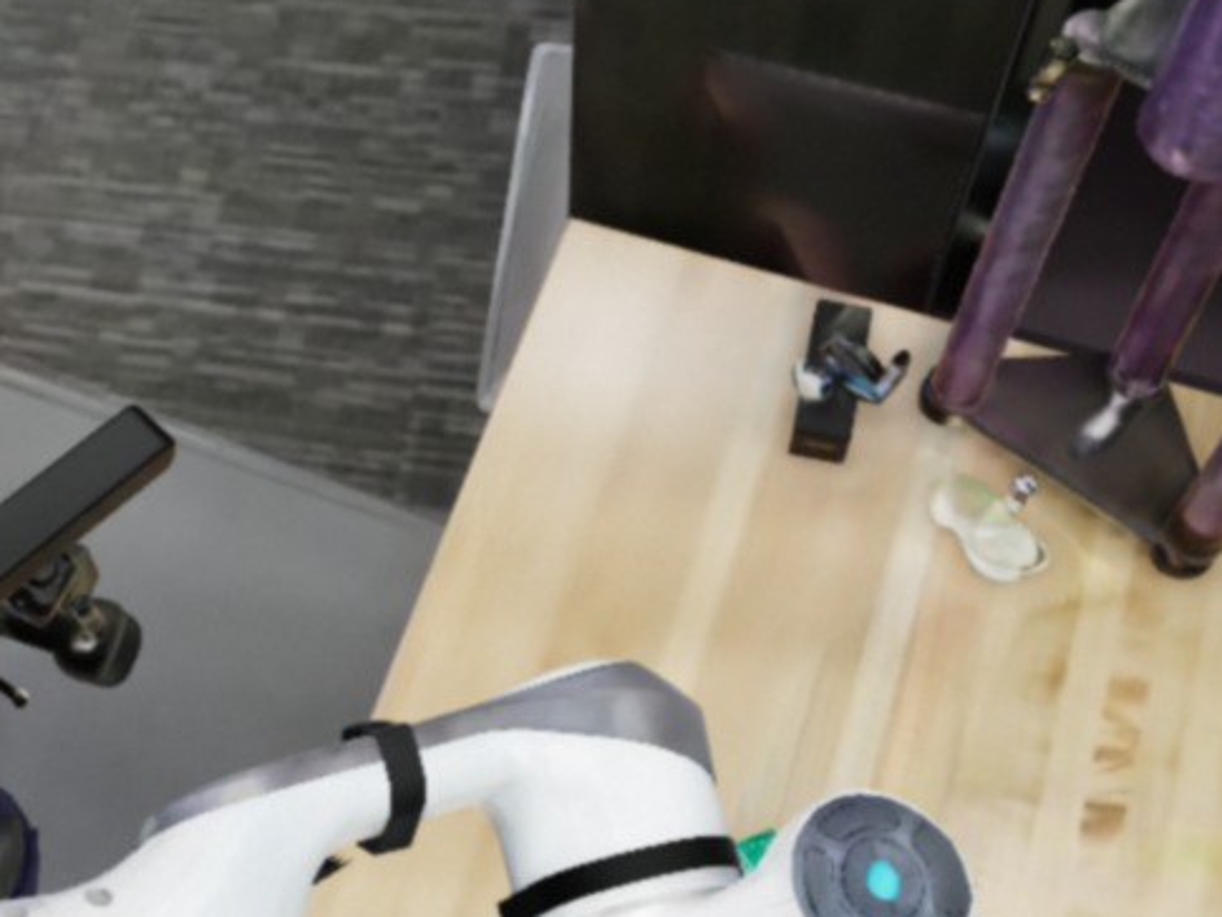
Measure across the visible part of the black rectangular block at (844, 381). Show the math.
Actual size ~ 12.2 cm
Opposite edges: (816, 459), (871, 310)
Size in the image = sqrt((871 - 816)**2 + (459 - 310)**2) = 159 px
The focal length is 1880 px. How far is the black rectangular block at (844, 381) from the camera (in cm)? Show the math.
Depth = focal length * actual size / size in the image = 1880 * 12.2 / 159 = 144.3 cm
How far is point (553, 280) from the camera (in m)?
1.511
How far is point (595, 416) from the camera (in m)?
1.443
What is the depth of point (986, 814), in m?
1.261
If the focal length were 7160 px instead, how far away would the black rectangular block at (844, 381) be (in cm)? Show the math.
Depth = focal length * actual size / size in the image = 7160 * 12.2 / 159 = 549.4 cm
